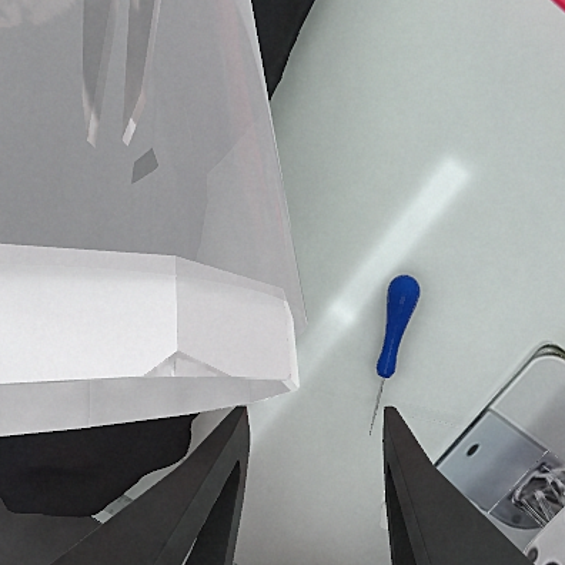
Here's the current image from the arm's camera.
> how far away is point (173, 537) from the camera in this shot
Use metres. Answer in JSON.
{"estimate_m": 0.092}
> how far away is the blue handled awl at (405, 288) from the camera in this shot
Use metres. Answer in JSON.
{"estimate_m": 0.308}
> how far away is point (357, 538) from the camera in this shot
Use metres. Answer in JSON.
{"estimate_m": 0.378}
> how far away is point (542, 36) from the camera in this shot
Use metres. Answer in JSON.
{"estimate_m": 0.282}
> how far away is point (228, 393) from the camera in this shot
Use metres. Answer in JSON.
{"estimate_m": 0.108}
